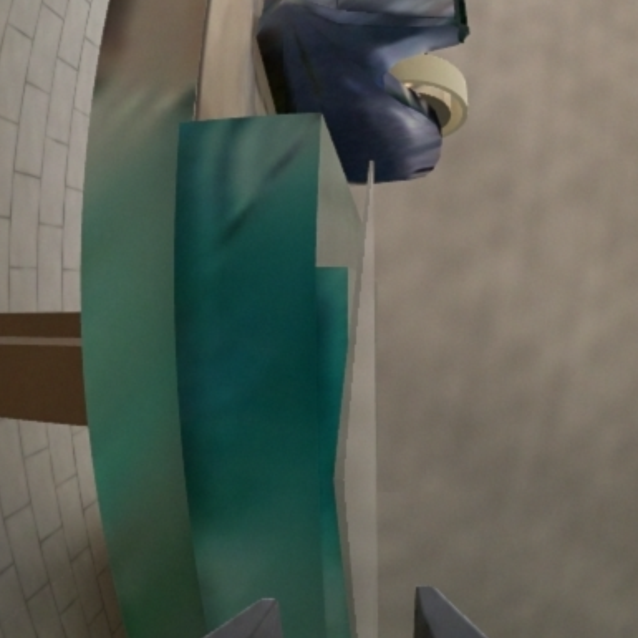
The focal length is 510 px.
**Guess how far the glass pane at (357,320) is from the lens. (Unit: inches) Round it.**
6 in

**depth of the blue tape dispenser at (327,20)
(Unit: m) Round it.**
0.23 m

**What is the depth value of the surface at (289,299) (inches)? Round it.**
6 in

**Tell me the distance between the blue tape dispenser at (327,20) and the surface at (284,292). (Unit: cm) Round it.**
17 cm

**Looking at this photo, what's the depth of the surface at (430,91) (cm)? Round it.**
31 cm

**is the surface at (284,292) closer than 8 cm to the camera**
No

